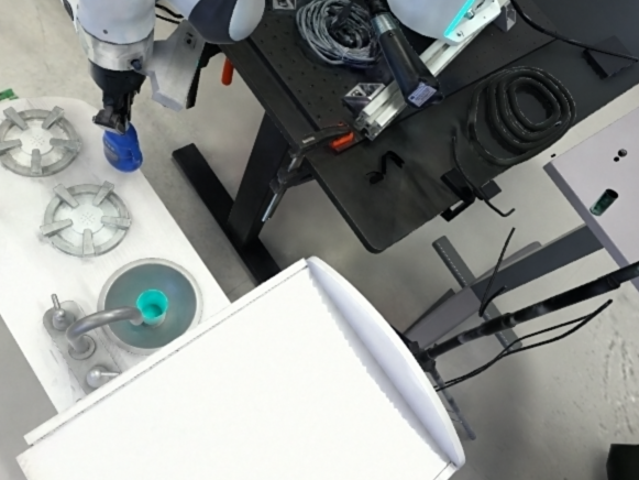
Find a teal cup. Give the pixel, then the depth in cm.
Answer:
(156, 303), 90.4 cm

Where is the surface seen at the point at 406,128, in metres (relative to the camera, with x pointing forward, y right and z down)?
(0.825, 0.139, -0.179)

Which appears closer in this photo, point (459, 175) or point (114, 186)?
point (459, 175)

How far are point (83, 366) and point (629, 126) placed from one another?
113.7 cm

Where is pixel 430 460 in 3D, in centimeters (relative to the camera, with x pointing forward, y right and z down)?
(50.2, 10.7, 21.3)

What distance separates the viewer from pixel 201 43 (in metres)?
0.703

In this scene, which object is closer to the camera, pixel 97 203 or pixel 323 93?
pixel 323 93

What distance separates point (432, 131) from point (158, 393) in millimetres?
593

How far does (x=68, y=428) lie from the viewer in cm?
42.5

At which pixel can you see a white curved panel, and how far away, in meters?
(390,349), 0.490 meters

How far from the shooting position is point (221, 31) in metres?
0.589

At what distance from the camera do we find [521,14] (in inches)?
35.33

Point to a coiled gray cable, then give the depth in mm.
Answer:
(360, 14), 866 mm

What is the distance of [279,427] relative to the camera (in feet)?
1.553

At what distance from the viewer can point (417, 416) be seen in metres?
0.515

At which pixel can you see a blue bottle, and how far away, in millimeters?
(127, 155), 846 millimeters

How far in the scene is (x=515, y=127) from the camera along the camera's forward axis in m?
0.861

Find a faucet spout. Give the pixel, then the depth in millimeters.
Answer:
(76, 338), 681 millimeters

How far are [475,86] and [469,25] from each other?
0.336 feet

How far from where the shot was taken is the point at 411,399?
0.506m

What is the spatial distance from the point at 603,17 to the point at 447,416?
1037 millimetres

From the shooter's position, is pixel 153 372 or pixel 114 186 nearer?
pixel 153 372
